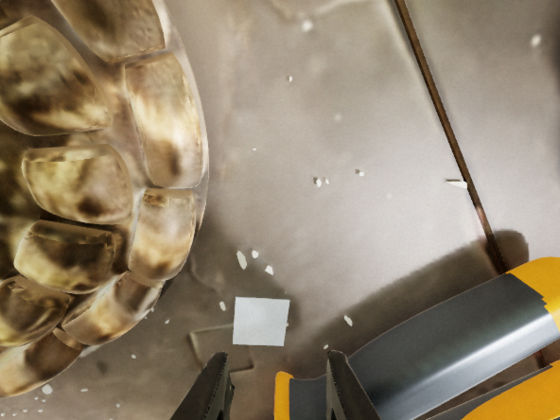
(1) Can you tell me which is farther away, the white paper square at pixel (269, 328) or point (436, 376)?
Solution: the white paper square at pixel (269, 328)
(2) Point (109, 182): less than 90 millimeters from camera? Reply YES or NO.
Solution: YES
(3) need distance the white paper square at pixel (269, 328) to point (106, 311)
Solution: about 54 millimeters
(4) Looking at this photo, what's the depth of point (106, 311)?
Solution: about 79 millimeters
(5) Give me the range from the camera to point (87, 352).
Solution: about 92 millimeters
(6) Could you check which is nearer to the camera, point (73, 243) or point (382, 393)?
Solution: point (73, 243)
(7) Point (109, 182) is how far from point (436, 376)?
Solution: about 103 millimeters
